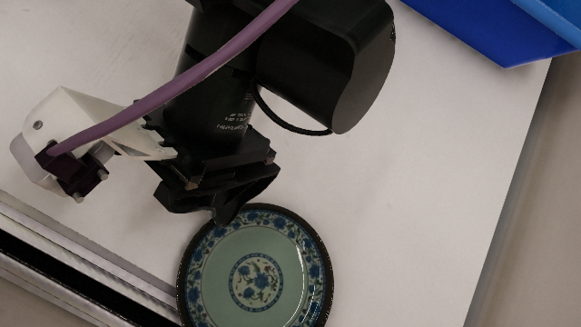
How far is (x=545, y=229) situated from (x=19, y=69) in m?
0.571

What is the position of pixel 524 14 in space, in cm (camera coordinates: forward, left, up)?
(48.1, -26.0, 16.5)

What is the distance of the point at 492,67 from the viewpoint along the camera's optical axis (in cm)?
58.6

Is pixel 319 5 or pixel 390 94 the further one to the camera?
pixel 390 94

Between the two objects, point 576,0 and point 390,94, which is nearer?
point 390,94

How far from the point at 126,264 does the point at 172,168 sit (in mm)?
176

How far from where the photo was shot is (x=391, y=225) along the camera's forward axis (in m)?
0.482

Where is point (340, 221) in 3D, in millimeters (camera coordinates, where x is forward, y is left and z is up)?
(461, -54, -62)

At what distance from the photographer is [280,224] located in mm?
427

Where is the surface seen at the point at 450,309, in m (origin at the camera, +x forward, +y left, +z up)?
(0.488, -0.181, -0.165)

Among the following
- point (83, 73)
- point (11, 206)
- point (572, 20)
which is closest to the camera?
point (11, 206)

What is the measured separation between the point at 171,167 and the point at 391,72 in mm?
347

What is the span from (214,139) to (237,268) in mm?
174

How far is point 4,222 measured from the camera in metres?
0.364

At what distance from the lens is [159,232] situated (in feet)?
1.292

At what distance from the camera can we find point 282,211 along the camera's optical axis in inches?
16.57

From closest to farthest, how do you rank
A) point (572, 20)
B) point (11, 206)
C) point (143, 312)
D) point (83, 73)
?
point (11, 206) < point (83, 73) < point (143, 312) < point (572, 20)

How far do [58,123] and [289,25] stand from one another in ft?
0.443

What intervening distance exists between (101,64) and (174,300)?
0.760ft

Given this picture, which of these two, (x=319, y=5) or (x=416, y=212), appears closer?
(x=319, y=5)

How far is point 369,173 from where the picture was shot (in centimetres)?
48.5

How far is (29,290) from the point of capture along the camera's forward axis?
39.3cm

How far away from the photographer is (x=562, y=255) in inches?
18.18
